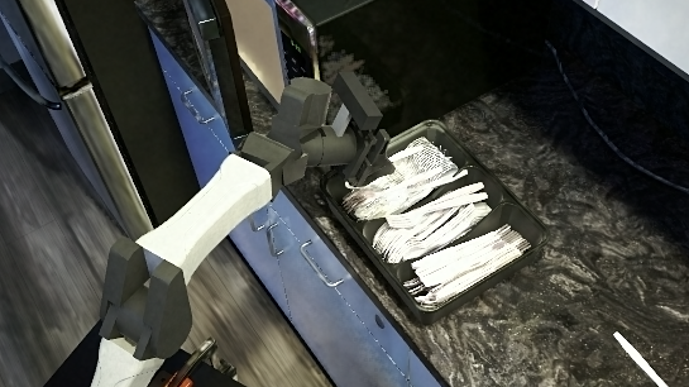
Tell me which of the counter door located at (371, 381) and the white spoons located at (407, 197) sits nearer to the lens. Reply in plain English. That's the white spoons.
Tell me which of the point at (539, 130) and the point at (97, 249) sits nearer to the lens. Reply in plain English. That's the point at (539, 130).
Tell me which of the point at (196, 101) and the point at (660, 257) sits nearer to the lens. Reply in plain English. That's the point at (660, 257).
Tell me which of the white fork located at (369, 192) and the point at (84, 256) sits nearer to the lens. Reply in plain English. That's the white fork located at (369, 192).
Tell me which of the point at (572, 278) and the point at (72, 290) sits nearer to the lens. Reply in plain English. That's the point at (572, 278).
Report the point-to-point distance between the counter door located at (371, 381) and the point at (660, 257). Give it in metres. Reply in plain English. roughly 0.62m
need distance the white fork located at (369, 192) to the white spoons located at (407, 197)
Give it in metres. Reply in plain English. 0.06m
